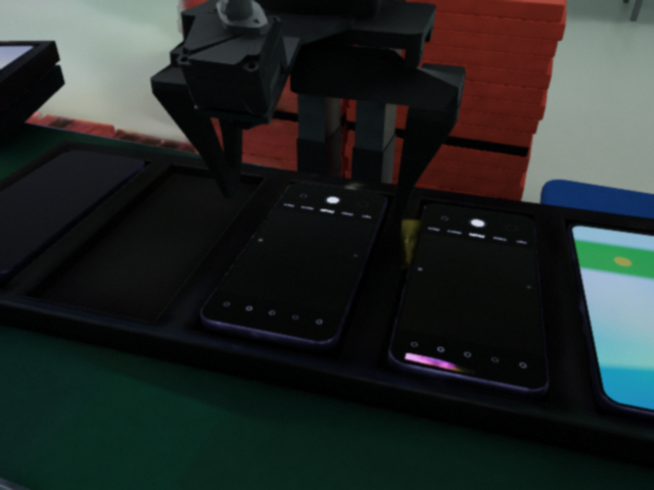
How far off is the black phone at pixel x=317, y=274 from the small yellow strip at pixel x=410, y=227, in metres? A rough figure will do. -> 0.08
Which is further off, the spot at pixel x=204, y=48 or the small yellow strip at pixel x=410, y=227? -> small yellow strip at pixel x=410, y=227
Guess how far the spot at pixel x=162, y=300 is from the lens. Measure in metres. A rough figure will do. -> 0.32
